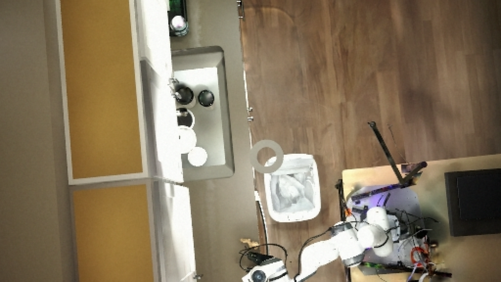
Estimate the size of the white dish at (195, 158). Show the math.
Physical span ≈ 11.0 cm
Edges: (197, 146), (197, 166)
Span in the image = 166 - 146 = 20 px
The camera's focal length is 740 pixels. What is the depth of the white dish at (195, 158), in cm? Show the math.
Depth = focal length · physical span / span in the image = 740 · 11.0 / 20 = 407.0 cm
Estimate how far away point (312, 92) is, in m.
4.960
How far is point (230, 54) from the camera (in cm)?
407.2
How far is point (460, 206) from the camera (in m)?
4.028
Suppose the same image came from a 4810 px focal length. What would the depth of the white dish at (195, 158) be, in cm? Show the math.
Depth = focal length · physical span / span in the image = 4810 · 11.0 / 20 = 2645.5 cm
